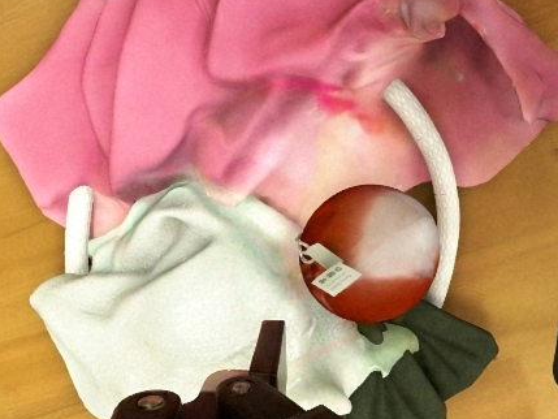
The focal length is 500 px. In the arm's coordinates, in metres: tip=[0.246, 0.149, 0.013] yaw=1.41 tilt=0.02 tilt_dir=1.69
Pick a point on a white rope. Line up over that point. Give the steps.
White rope: at (440, 168)
Going straight down, the gripper lands at: (381, 261)
Offset right in the image ≈ 0.040 m
Offset up in the image ≈ 0.038 m
Image right, in the arm's axes = (cos(yaw), sin(yaw)) = (cos(1.41), sin(1.41)) = (0.160, 0.987)
Image up, in the arm's axes = (-sin(yaw), cos(yaw)) = (-0.987, 0.160)
Move = offset right · image right + offset up · image up = 0.040 · (0.160, 0.987) + 0.038 · (-0.987, 0.160) = (-0.031, 0.046) m
Target = tip + move = (0.246, 0.149) + (-0.031, 0.046) = (0.215, 0.195) m
Distance to move = √((-0.031)² + 0.046²) = 0.055 m
Lined up before moving (within 0.02 m)? 0.055 ≥ 0.02, so no
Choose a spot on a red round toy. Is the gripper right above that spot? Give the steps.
Red round toy: at (360, 262)
Going straight down, the gripper lands at: (381, 261)
Offset right in the image ≈ -0.010 m
Offset up in the image ≈ -0.001 m
Image right, in the arm's axes = (cos(yaw), sin(yaw)) = (cos(1.41), sin(1.41)) = (0.160, 0.987)
Image up, in the arm's axes = (-sin(yaw), cos(yaw)) = (-0.987, 0.160)
Move = offset right · image right + offset up · image up = -0.010 · (0.160, 0.987) + (-0.001) · (-0.987, 0.160) = (-0.001, -0.010) m
Target = tip + move = (0.246, 0.149) + (-0.001, -0.010) = (0.245, 0.139) m
Distance to move = √((-0.001)² + (-0.010)²) = 0.010 m
Lined up (within 0.02 m)? 0.010 < 0.02, so yes
